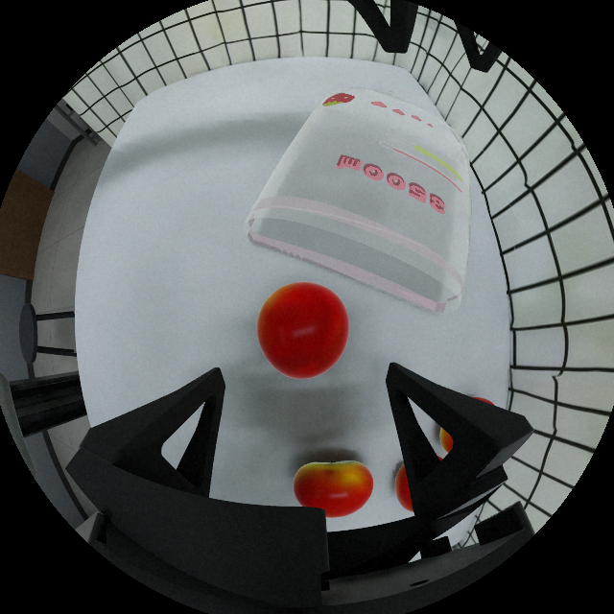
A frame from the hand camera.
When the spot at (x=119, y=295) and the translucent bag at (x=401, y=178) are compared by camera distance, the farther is the spot at (x=119, y=295).
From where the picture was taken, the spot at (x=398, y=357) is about 20.3 cm away.
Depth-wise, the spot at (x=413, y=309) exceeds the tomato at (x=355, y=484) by 7.1 cm.
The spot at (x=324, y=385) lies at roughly 20.0 cm from the camera.
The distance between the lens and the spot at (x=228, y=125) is 22.4 cm.
